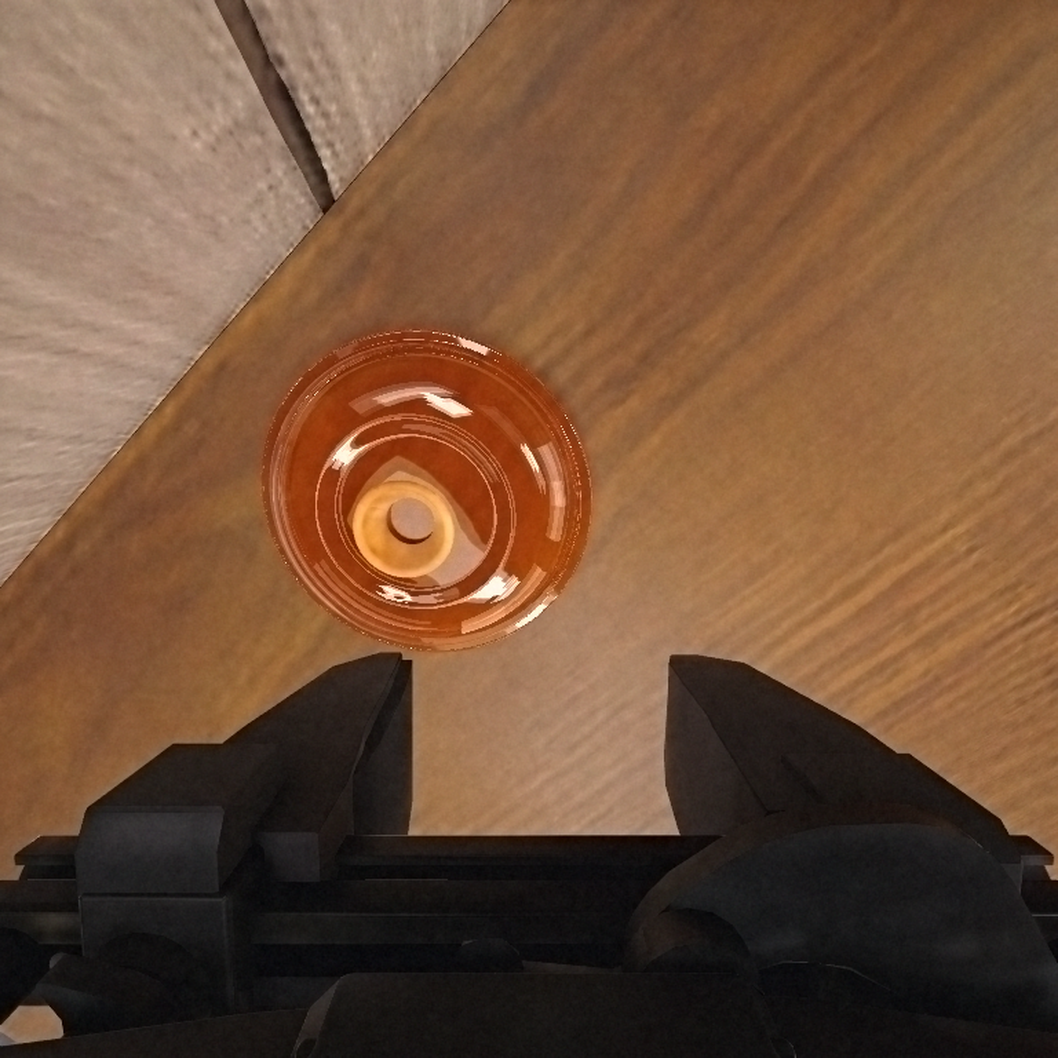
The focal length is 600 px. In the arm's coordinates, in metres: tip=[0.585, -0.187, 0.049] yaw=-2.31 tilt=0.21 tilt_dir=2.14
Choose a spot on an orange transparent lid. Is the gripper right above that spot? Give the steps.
Orange transparent lid: at (433, 503)
Where the gripper would land: (548, 578)
Offset right in the picture: about -0.026 m
Offset up in the picture: about 0.024 m
Picture right, in the arm's axes = (cos(yaw), sin(yaw)) = (cos(-2.31), sin(-2.31)) = (-0.674, -0.739)
Picture up, in the arm's axes = (-sin(yaw), cos(yaw)) = (0.739, -0.674)
Move = offset right * picture right + offset up * picture up = -0.026 * (-0.674, -0.739) + 0.024 * (0.739, -0.674) = (0.035, 0.003) m
Target = tip + move = (0.585, -0.187) + (0.035, 0.003) = (0.620, -0.184) m
Distance to move = sqrt(0.035^2 + 0.003^2) = 0.035 m
Lined up (within 0.02 m)? 0.035 >= 0.02, so no
